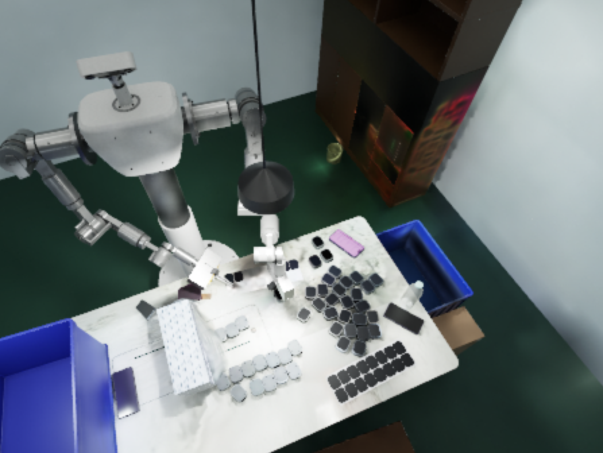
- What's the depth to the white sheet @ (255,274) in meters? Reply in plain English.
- It's roughly 1.66 m from the lens.
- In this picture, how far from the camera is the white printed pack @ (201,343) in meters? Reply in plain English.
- I'd estimate 1.42 m.
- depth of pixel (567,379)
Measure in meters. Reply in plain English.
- About 2.18 m.
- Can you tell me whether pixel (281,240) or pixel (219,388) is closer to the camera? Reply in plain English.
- Pixel (219,388) is the nearer one.
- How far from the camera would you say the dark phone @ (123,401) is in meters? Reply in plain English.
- Maybe 1.31 m.
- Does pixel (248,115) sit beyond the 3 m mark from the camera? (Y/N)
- N.
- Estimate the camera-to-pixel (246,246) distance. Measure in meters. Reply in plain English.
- 2.61 m from the camera.
